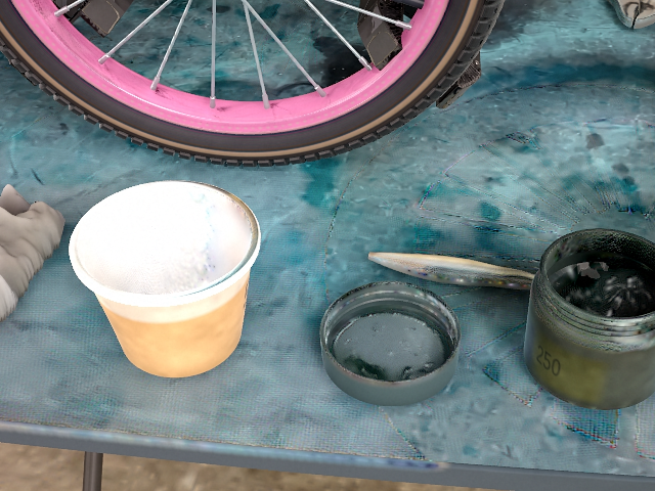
> Depth reading at the pink rimmed bicycle wheel at (39, 24) in centimeters? Return JSON.
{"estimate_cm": 70.8}
> If I'm looking through this camera, how far away is the beige toothbrush at (432, 266) in centimeters? Return JSON.
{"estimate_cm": 68.3}
> Of the plastic tub at (140, 242) and the spot at pixel (494, 142), is the latter farther from the camera? Return JSON.
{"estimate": true}
> For this photo, is the spot at pixel (571, 141) or the spot at pixel (486, 401) closer to the camera? Return JSON.
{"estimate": "spot at pixel (486, 401)"}
> Depth to the spot at pixel (442, 18), please. Report lengths in centimeters. Return JSON.
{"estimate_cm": 67.8}
> Distance of the dark jar lid at (406, 335) from camera < 100 cm? Return JSON.
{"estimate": true}
> what is distance of the spot at pixel (111, 289) to the camera
Report lengths in centimeters. Return JSON.
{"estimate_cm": 56.5}
> Kindly provide the distance between the dark jar lid at (406, 335) and the beige toothbrush at (432, 266). Report lengths in centimeters. Return JSON.
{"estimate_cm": 6.0}
